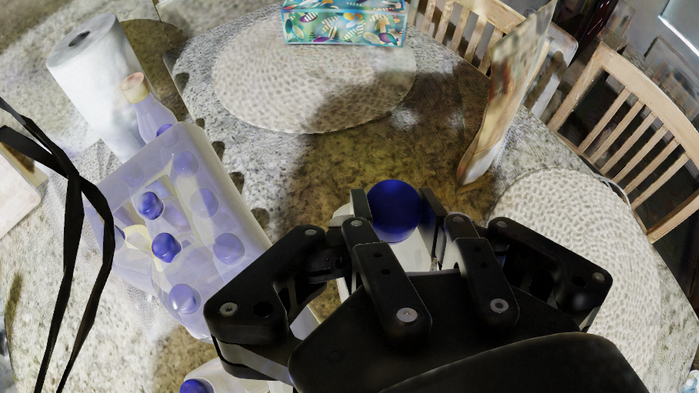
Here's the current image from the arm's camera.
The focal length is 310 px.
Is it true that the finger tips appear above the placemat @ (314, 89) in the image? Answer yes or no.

No

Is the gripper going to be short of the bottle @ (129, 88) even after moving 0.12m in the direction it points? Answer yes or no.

Yes

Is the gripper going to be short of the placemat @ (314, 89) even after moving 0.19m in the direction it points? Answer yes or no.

Yes

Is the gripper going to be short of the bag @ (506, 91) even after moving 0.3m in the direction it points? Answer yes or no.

No

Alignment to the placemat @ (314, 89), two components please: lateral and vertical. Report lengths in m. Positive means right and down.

(-0.061, -0.038)

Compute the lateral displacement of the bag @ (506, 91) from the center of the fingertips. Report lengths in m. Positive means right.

+0.154

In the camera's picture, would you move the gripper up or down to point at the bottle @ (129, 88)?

up

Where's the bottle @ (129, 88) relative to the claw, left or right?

left

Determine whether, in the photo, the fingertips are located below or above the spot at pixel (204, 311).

Above

